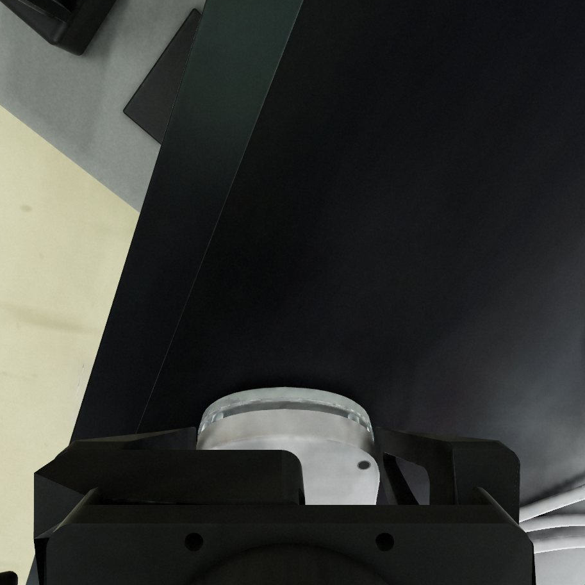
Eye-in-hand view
How far apart, point to point, are the spot at [231, 446] and the spot at [473, 25] in inches?
8.0

If I drew a straight line from the spot at [433, 126] to the spot at [316, 438], how long would it be in inches?
5.8

What's the distance between the spot at [559, 318] and the spot at [554, 546] in inches?
6.8

what is distance of the spot at [231, 446] to the camera
Report lengths in inches.
6.6

How far away does the spot at [316, 438] sit from the point where this was shot in inches?
6.6

Seen from the camera, which is farther off, the spot at [433, 126] or the spot at [559, 318]?
spot at [559, 318]

